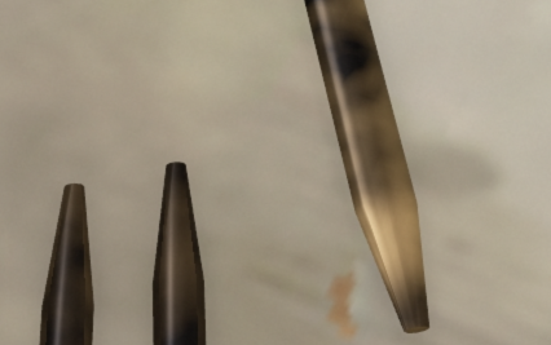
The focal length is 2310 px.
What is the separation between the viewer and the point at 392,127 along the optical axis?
0.466m

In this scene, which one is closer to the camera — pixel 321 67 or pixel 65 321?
pixel 65 321

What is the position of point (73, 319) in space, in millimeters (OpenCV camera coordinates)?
(-38, 28, 439)

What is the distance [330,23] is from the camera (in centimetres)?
48.1

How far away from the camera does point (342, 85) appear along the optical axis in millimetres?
472

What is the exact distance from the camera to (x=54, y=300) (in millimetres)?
442

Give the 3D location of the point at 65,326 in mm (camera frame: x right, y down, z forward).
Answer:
(-40, 29, 438)

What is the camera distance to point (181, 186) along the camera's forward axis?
46.0 cm

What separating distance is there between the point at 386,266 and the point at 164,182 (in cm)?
4.9

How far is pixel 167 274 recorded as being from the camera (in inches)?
17.53

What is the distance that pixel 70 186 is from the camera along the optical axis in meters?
0.461

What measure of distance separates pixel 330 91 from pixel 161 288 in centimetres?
5.9

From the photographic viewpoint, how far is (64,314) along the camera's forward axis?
44.0 cm

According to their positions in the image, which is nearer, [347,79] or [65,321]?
[65,321]

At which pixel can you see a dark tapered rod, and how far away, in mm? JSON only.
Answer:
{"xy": [172, 290], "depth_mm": 443}

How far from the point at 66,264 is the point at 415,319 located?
68 mm

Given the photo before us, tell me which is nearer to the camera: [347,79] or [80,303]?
[80,303]

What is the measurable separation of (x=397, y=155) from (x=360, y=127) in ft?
0.033
